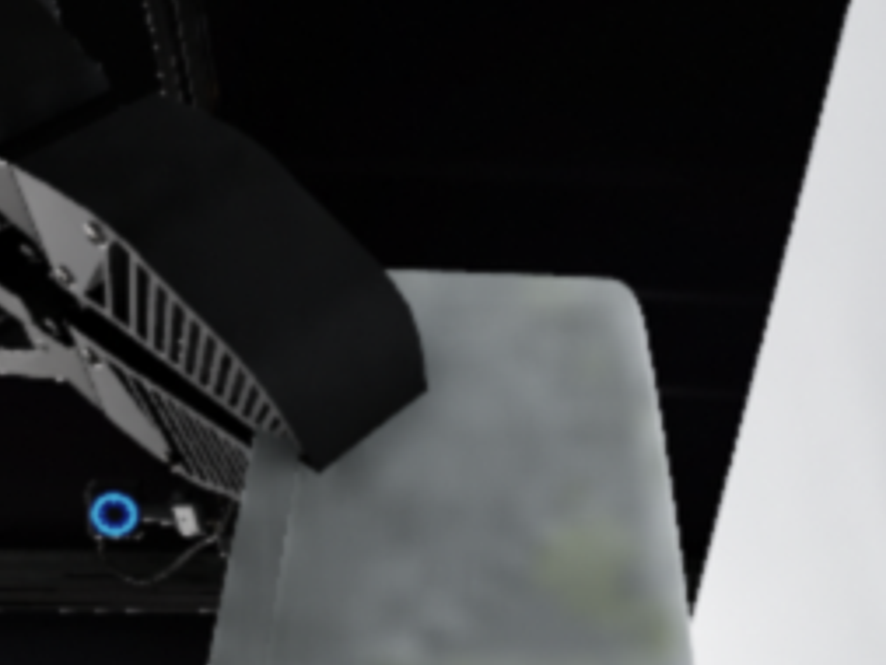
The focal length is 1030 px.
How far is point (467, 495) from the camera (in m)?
0.142
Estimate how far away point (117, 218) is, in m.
0.142
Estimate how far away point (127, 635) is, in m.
1.519
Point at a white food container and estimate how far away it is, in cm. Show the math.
Pixel: (499, 568)
Endpoints: (210, 656), (693, 656)
Apparent size = 693 − 210 = 483 px
True size ≈ 5.9 cm
Distance from the camera = focal length × true size / apparent size = 1030 × 5.9 / 483 = 12.6 cm
